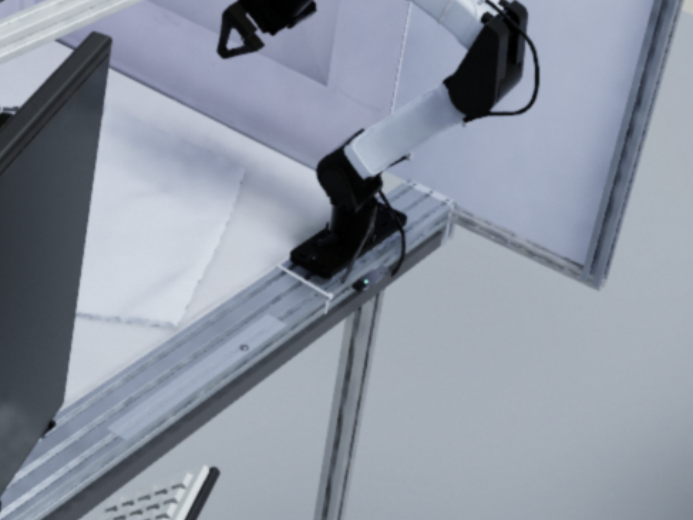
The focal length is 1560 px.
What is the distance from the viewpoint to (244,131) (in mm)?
2452

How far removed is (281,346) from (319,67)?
467 mm

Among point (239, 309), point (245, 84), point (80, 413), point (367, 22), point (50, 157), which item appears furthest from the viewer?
point (245, 84)

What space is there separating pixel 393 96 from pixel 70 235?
1.305 m

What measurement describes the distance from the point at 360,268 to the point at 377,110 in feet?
0.842

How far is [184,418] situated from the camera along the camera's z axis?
1.929 metres

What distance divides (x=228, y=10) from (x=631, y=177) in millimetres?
597

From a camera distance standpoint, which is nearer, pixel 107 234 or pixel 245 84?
pixel 107 234

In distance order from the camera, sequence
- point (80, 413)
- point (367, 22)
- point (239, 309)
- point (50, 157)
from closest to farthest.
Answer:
point (50, 157)
point (80, 413)
point (239, 309)
point (367, 22)

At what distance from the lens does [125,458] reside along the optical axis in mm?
1858

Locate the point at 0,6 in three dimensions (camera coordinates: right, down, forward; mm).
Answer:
(-570, -418, 2562)

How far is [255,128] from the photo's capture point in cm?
243.5

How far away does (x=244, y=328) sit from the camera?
2.017 metres

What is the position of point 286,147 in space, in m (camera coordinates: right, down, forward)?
(-0.093, -0.174, 2.410)

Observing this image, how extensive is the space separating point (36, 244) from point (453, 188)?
145.5 centimetres

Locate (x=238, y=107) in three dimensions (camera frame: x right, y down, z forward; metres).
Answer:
(-0.170, -0.239, 2.439)

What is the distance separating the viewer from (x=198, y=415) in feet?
6.360

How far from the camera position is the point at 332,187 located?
2.098 m

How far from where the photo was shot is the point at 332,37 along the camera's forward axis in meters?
2.269

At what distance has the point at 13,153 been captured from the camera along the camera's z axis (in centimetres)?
82.8

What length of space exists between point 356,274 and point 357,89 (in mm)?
299

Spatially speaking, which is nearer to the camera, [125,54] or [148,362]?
[148,362]

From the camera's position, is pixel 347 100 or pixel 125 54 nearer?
pixel 347 100
